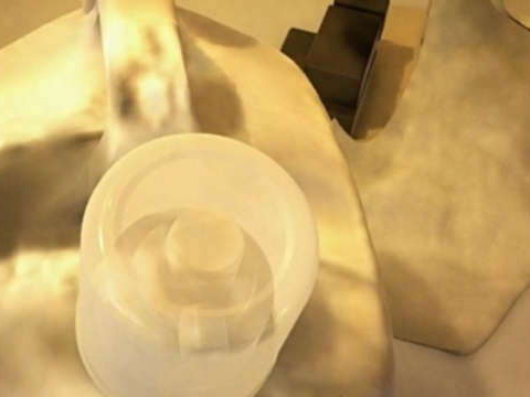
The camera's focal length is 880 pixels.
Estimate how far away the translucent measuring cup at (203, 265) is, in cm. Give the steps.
Physical size ≈ 6.0 cm
Edges: (79, 265), (319, 265)
Size in pixels = 319 − 79 = 240 px
Distance from the camera = focal length × physical size / size in pixels = 880 × 6.0 / 240 = 22.0 cm
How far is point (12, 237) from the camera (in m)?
0.296
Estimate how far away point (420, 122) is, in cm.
58.2
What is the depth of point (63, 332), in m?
0.277
